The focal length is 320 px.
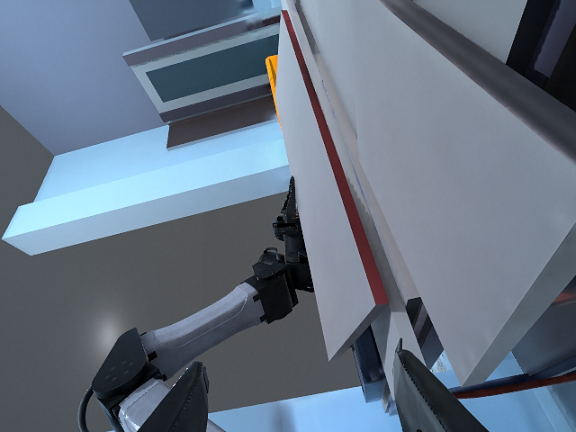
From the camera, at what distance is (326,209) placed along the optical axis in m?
0.391

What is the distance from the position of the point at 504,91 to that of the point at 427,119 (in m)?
0.046

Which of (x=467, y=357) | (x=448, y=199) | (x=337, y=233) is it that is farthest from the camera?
(x=337, y=233)

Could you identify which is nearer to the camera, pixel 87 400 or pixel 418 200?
pixel 418 200

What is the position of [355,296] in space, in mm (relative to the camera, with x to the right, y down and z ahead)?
(65, 77, 307)

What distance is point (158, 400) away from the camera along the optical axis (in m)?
0.348

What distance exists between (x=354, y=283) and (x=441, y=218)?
0.174m

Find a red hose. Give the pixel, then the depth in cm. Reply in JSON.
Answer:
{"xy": [528, 384], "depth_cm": 40.2}

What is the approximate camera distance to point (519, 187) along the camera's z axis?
89 mm

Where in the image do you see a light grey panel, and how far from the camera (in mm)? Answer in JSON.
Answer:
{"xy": [325, 236], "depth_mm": 402}

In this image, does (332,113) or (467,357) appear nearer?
(467,357)

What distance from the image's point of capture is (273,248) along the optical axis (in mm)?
658

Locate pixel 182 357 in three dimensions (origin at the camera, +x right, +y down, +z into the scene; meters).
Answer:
(-0.153, 0.205, 0.462)

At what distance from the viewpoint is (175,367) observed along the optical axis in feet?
1.501

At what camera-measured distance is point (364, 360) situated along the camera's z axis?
0.634m

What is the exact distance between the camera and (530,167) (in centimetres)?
8.2

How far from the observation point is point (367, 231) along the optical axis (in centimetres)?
31.4

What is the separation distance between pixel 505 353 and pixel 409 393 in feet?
0.286

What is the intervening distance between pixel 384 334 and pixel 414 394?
27.9 centimetres
